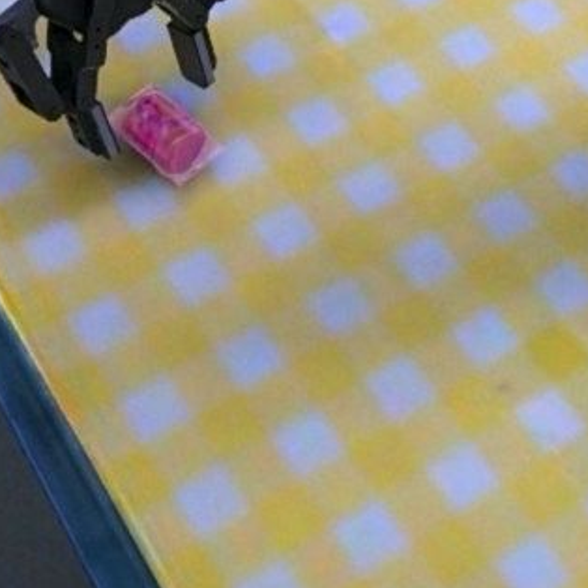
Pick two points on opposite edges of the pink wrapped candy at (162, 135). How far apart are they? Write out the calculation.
True span ≈ 3.2 cm
Edge pixels: (144, 155), (185, 112)
Span in pixels = sqrt((185 - 144)^2 + (155 - 112)^2) = 59 px
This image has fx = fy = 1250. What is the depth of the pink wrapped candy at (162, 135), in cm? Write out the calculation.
Distance from the camera = focal length * true span / span in pixels = 1250 * 3.2 / 59 = 67.8 cm
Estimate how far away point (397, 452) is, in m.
0.607
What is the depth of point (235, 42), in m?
0.742
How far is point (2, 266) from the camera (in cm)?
64.7
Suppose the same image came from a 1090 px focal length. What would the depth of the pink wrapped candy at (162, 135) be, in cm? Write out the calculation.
Distance from the camera = focal length * true span / span in pixels = 1090 * 3.2 / 59 = 59.1 cm
